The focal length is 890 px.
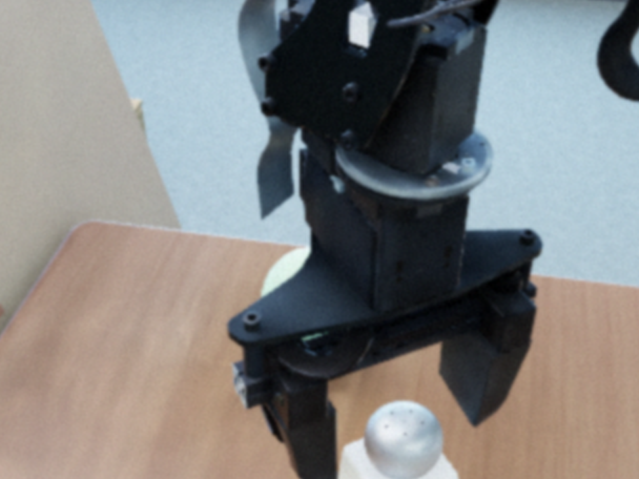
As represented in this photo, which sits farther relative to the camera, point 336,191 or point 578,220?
point 578,220

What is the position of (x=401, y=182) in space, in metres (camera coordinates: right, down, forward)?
(0.020, -0.014, 0.214)

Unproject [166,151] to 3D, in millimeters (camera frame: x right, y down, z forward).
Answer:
(-312, -180, 1833)

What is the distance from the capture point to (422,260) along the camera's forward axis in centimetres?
23.6

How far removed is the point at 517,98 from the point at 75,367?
5.716 feet

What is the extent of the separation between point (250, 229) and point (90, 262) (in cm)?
116.2

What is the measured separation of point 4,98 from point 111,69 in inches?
4.47

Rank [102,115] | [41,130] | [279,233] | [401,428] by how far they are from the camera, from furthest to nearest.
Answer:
[279,233] → [102,115] → [41,130] → [401,428]

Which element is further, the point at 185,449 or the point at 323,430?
the point at 185,449

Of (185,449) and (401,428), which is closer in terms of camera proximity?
(401,428)

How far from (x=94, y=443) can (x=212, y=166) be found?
4.736 ft

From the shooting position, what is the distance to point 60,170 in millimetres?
489

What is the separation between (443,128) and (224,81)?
191.1 cm

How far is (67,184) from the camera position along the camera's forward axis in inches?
19.51

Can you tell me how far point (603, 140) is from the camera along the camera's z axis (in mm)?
1862

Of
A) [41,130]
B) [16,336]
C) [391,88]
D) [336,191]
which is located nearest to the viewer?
[391,88]

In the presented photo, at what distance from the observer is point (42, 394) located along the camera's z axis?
389mm

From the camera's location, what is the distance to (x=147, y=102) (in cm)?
199.6

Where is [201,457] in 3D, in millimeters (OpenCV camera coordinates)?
(-48, 88, 361)

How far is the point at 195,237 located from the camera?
18.73 inches

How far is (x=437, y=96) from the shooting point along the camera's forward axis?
0.200 m

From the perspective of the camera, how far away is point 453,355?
0.294 metres

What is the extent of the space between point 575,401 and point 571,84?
1.795 m
